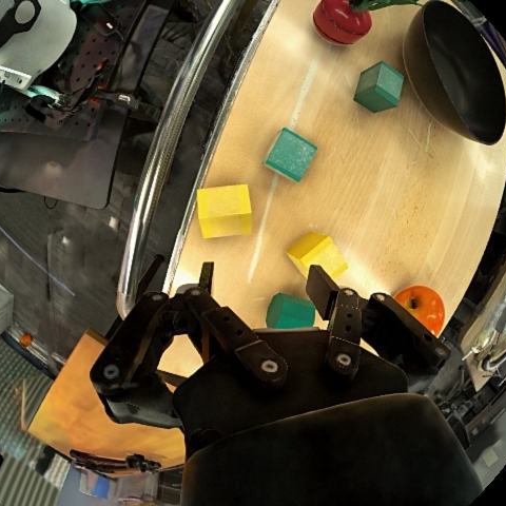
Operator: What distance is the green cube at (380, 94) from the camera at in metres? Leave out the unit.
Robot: 0.141
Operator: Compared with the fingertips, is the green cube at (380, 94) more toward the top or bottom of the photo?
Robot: Top.
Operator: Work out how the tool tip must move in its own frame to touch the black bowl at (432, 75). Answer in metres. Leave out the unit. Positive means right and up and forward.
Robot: [0.158, 0.179, 0.007]
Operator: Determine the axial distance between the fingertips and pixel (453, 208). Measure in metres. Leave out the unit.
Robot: 0.062
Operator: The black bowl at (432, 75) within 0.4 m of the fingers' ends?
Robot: Yes.
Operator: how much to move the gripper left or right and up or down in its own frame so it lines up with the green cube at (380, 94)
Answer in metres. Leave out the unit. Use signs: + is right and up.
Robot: [0.105, 0.146]
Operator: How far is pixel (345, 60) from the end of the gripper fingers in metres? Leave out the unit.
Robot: 0.223
